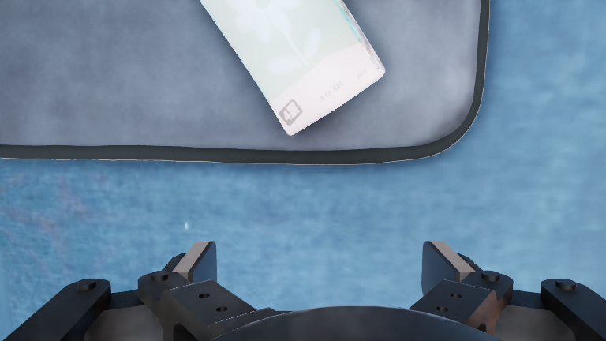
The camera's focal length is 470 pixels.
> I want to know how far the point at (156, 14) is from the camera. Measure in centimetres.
23.9
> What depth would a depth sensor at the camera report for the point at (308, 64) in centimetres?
21.7
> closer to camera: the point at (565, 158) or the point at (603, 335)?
point at (603, 335)
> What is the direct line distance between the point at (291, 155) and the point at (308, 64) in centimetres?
5.3
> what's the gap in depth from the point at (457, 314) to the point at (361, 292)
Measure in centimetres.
17.2
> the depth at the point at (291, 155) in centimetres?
24.9
